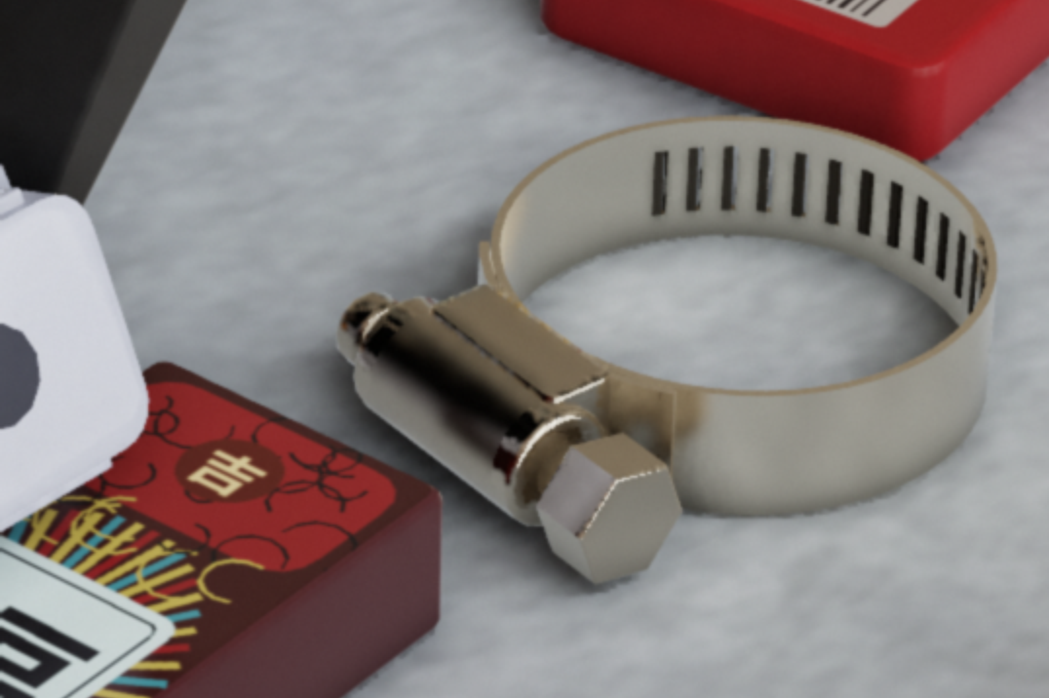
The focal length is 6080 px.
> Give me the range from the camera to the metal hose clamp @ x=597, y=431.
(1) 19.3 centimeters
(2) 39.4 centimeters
2
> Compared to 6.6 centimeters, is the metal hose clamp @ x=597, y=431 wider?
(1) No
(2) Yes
1
